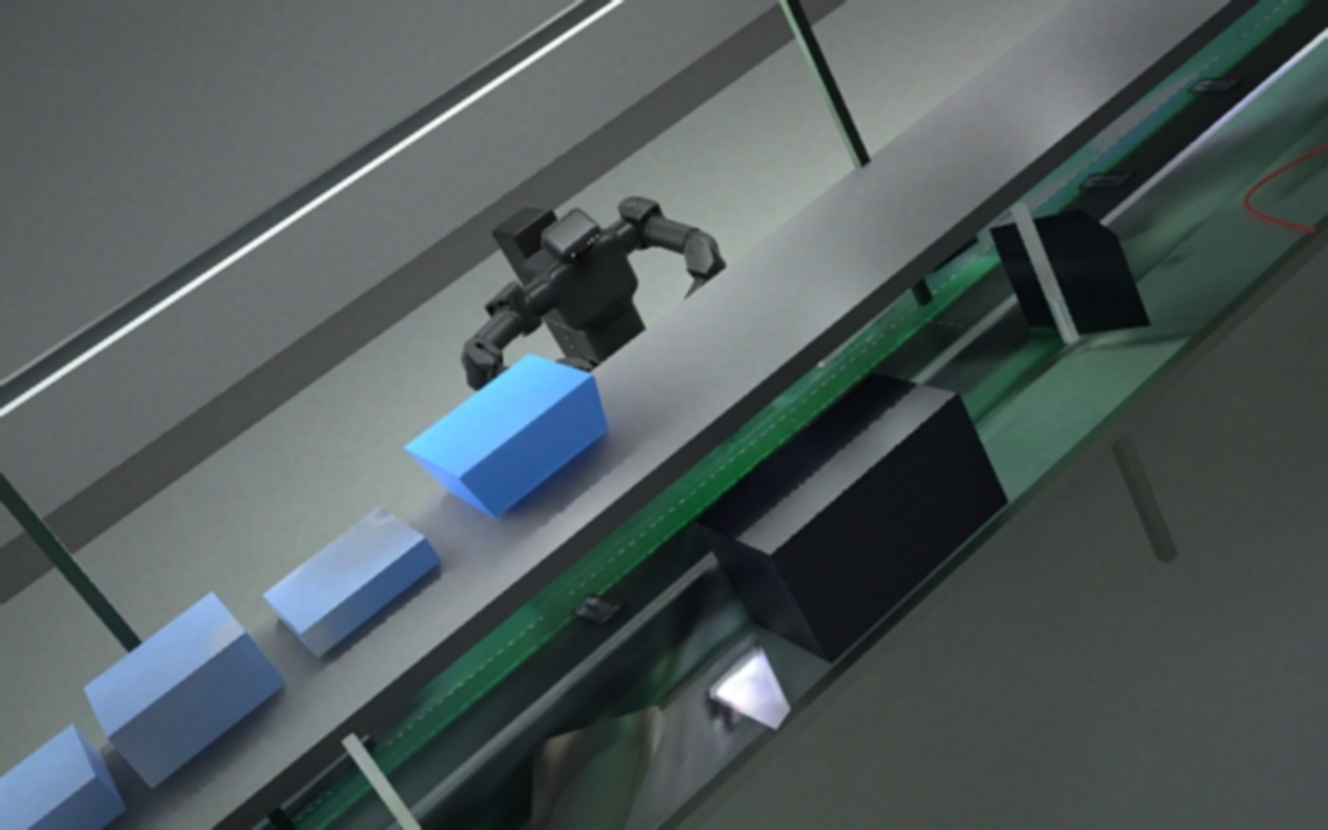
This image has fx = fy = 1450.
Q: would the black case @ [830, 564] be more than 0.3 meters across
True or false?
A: true
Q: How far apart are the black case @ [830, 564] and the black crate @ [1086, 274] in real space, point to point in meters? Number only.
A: 1.07
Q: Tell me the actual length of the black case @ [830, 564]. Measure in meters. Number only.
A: 0.63
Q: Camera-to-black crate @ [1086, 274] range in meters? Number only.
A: 3.46
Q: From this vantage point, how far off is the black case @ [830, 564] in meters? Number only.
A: 2.93
